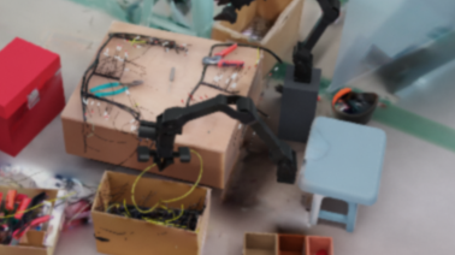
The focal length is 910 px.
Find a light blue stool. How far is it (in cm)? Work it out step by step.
Position in the image: (355, 156)
Endpoints: (331, 220), (352, 122)
Apparent size = sqrt((352 - 331)^2 + (220 - 122)^2) = 100 px
True size ≈ 40.4 cm
Depth = focal length * true size / apparent size = 910 * 40.4 / 100 = 367.6 cm
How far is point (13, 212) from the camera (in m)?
3.382
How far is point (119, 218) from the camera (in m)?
3.172
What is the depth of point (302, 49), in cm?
348.7
